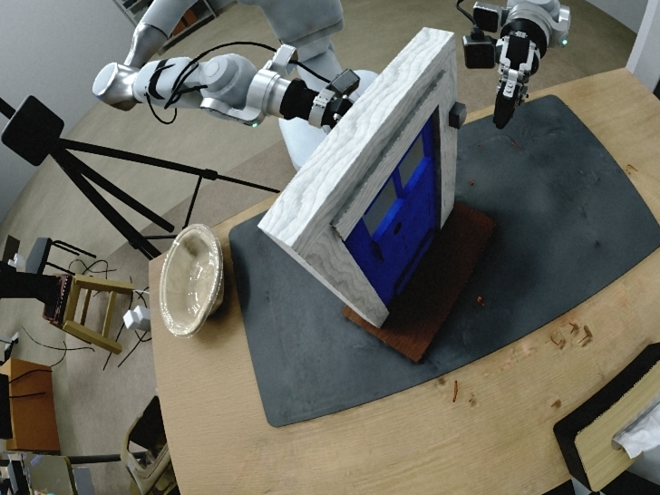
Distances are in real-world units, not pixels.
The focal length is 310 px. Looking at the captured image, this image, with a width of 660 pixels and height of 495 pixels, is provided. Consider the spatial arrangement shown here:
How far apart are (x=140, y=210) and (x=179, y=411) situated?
0.717 m

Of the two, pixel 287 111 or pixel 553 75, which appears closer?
pixel 287 111

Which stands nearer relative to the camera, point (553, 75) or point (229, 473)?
point (229, 473)

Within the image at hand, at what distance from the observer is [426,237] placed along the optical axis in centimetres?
44.1

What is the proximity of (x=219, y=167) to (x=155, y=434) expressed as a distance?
1.608m

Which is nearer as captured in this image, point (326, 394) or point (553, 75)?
point (326, 394)

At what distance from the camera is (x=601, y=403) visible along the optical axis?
264 mm

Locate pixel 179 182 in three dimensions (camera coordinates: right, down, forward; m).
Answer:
(-1.043, -0.451, 1.952)

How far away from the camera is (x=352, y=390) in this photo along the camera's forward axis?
434 mm

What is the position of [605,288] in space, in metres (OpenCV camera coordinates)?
(0.444, 0.064, 0.361)

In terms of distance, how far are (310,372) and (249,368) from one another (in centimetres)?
11.5

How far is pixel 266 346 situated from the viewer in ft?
1.654

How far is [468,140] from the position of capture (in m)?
0.538

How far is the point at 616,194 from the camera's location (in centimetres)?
39.9

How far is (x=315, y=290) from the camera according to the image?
1.697 ft

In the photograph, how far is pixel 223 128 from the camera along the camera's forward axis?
6.664ft

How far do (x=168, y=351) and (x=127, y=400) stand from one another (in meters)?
1.380
